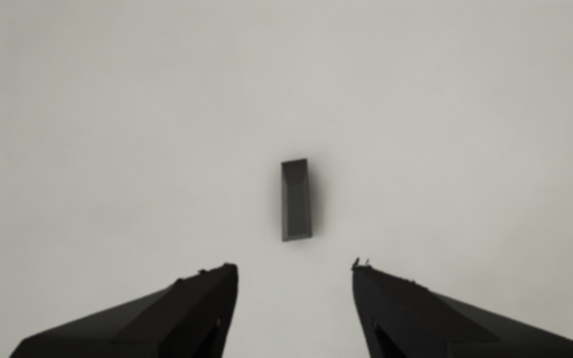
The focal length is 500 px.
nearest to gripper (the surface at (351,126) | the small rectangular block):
the small rectangular block
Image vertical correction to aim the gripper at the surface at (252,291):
down
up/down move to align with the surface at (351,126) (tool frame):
up 0.02 meters
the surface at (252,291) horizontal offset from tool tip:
left 0.02 meters
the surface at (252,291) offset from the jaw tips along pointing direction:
0.09 meters
